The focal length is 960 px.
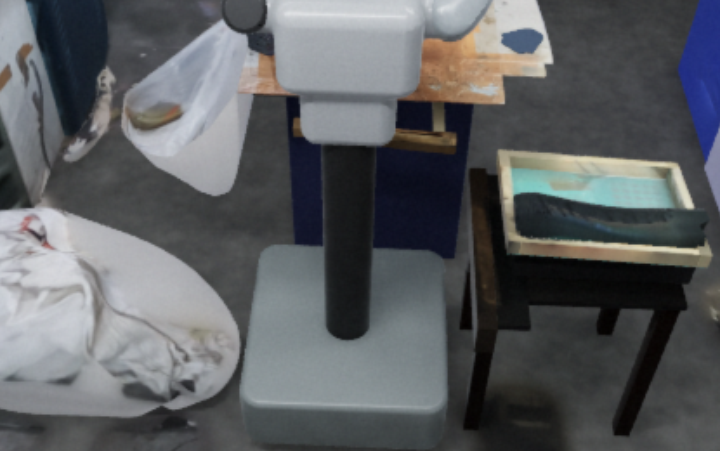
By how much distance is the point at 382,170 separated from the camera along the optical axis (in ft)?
9.78

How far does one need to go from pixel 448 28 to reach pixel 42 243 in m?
1.77

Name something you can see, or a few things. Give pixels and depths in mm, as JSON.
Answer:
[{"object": "crumpled white bag", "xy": [35, 347], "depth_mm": 2762}, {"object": "translucent plastic bag", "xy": [188, 150], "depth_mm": 2615}, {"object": "dark roll", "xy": [686, 226], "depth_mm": 2299}]

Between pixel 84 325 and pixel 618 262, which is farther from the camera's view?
pixel 84 325

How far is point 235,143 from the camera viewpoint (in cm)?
259.5

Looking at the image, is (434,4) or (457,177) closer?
(434,4)

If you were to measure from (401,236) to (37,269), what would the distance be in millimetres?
1162

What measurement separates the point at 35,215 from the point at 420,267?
1305mm

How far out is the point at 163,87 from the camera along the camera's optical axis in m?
2.97

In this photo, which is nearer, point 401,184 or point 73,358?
point 73,358

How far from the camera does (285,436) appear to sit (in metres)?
2.67

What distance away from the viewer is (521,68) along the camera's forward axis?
253.4 centimetres

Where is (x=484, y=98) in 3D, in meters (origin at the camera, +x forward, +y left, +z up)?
(2.448, -0.319, 0.326)

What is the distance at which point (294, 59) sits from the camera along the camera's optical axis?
195.8 cm

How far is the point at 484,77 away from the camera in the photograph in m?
2.51

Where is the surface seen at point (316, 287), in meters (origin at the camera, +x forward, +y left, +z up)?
(2.843, 0.129, -0.183)

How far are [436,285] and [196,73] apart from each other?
0.96 metres

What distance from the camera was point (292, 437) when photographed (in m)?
2.68
